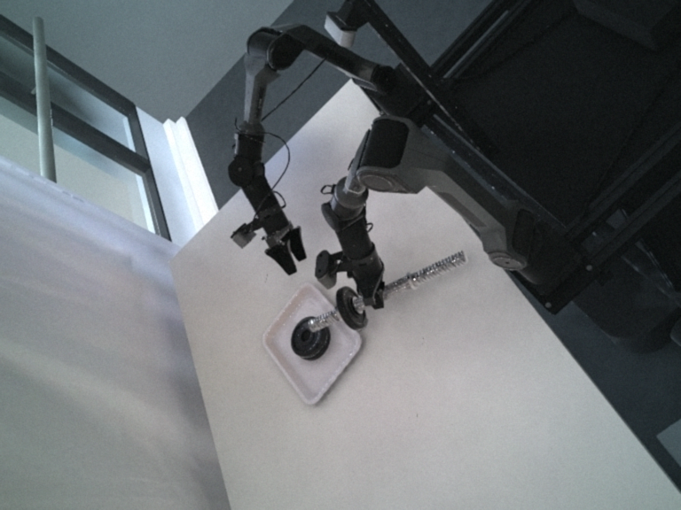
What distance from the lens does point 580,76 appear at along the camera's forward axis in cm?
128.4

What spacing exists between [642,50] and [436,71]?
0.47 meters

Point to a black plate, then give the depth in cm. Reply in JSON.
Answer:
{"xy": [317, 336], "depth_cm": 137.6}

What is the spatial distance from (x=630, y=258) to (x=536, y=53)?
0.57 meters

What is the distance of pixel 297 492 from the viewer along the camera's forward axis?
1.29 meters

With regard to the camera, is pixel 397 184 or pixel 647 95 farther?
pixel 647 95

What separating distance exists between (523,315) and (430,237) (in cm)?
28.9

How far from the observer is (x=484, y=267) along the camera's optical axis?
1.23 m

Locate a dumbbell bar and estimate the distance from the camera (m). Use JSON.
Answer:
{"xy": [398, 286], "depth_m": 1.214}

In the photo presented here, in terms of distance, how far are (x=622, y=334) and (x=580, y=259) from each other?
0.60 metres

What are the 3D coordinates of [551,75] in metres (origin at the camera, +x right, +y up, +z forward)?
(0.454, 0.385, 1.330)

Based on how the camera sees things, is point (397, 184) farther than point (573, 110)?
No

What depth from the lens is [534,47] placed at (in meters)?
1.39

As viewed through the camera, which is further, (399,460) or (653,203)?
(399,460)

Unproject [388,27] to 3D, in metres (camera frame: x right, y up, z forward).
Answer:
(0.081, 0.382, 1.037)

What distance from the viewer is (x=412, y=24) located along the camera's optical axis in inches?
112.71

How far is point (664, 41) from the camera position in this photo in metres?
1.18

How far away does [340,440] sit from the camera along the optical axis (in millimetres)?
1272

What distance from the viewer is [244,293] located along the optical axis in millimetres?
1648
